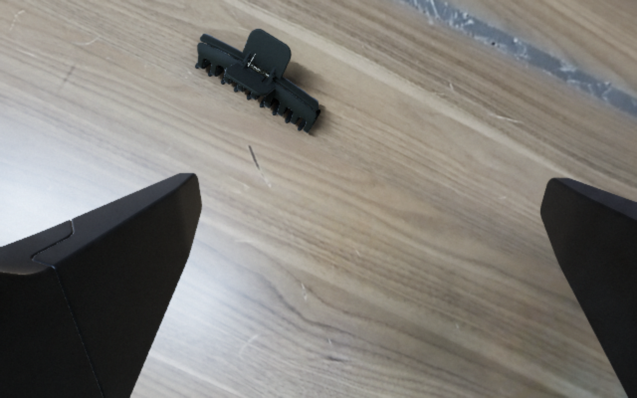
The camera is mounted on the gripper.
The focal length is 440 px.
I want to know how far the black hair clip at (262, 77) is from the camera.
=> 33.0 cm
Of the spot at pixel (92, 262) and the spot at pixel (318, 191), is the latter farther from the camera?
=> yes
what is distance of the spot at pixel (358, 0) to the camera
=> 39.0 cm
Is distance camera to the spot at pixel (555, 364) smaller than 60 cm?
=> yes
How far away does the spot at pixel (208, 8) sit from the point where this was shot?
=> 37.1 cm
